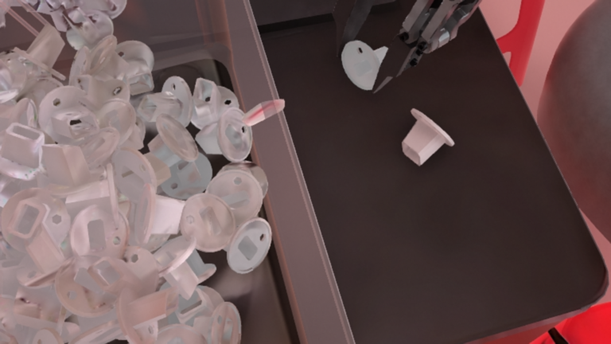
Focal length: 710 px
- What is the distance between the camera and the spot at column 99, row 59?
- 43.6 cm
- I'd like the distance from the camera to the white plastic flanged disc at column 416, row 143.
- 43.9 cm
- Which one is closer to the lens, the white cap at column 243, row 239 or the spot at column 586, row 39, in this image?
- the white cap at column 243, row 239
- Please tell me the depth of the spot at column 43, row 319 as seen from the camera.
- 35.0 cm
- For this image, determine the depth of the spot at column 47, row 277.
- 35.0 cm
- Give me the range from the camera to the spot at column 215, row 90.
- 45.1 cm
